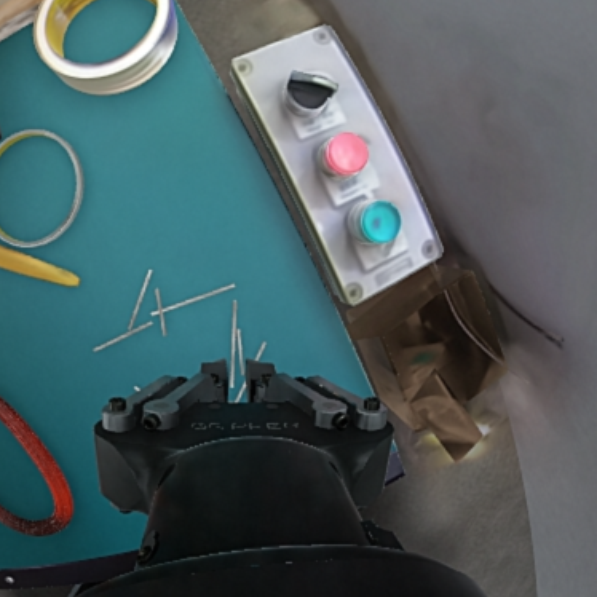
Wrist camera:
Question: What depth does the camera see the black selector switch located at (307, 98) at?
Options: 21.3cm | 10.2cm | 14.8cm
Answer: 21.3cm

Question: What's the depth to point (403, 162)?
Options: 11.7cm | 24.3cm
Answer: 24.3cm

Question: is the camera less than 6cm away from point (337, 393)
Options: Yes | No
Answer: No

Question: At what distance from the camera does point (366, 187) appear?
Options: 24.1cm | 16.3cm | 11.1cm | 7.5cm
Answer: 24.1cm

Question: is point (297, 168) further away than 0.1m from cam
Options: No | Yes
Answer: Yes

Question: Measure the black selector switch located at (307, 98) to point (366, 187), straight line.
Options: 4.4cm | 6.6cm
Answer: 6.6cm

